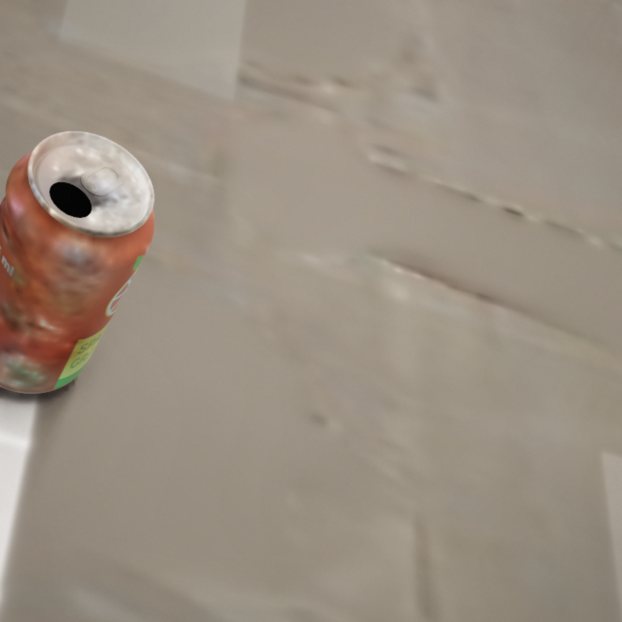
<question>How far off is the soda can @ (83, 187) from whoever took this picture?</question>
<answer>61.3 cm.</answer>
<question>Depth to point (65, 223), please.</question>
<answer>59.4 cm.</answer>
<question>Please report the distance between the lens and point (37, 241).</question>
<answer>60.0 cm.</answer>
<question>Tell me the distance from the viewpoint to point (10, 357).</question>
<answer>65.5 cm.</answer>
<question>Checking: how far is point (129, 274) from the soda can @ (83, 187)?</question>
<answer>4.2 cm.</answer>
